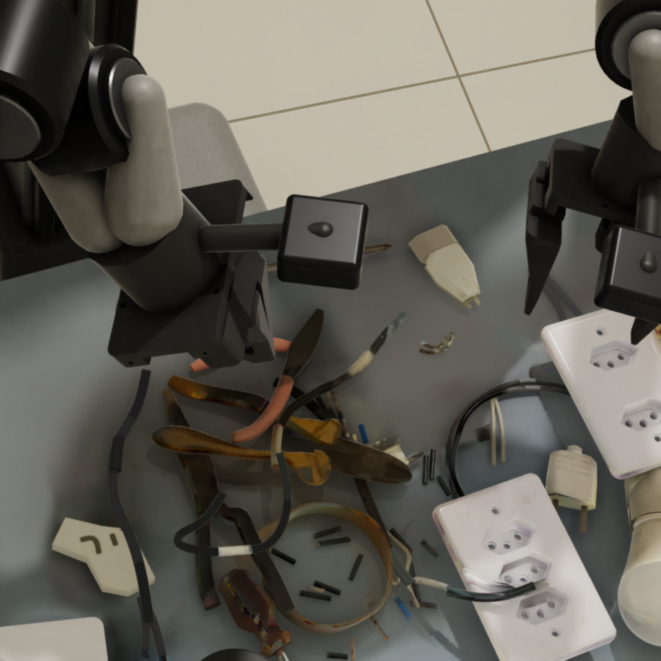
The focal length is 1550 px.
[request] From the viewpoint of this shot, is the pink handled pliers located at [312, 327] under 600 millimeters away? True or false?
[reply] False
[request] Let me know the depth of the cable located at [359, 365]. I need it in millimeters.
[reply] 1035 millimeters
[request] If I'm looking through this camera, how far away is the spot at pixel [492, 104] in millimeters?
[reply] 2095 millimeters
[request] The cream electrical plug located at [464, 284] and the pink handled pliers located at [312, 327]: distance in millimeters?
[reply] 113 millimeters
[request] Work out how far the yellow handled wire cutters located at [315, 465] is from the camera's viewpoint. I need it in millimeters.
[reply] 982 millimeters
